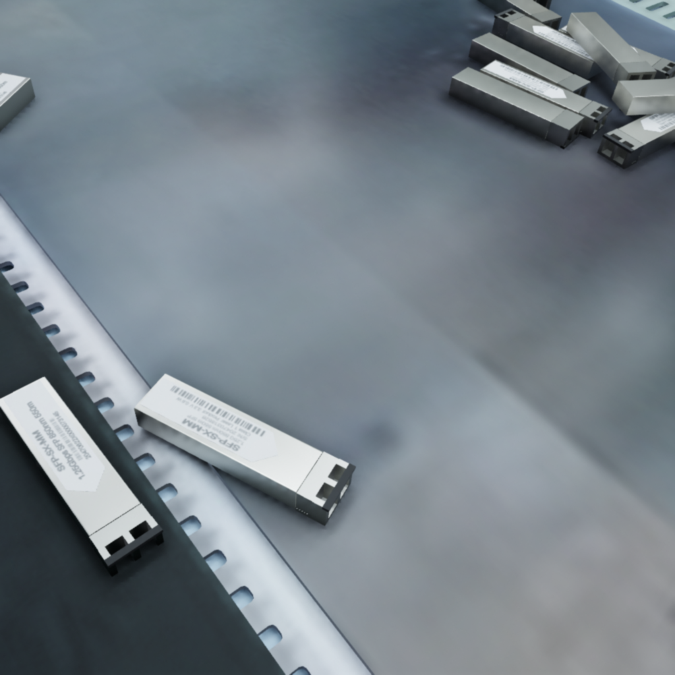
depth at the transceiver at (569, 52): 33.8 cm
point (221, 214) camera distance: 25.4 cm
point (455, 349) distance from viewpoint: 22.0 cm
estimated depth of point (165, 8): 35.5 cm
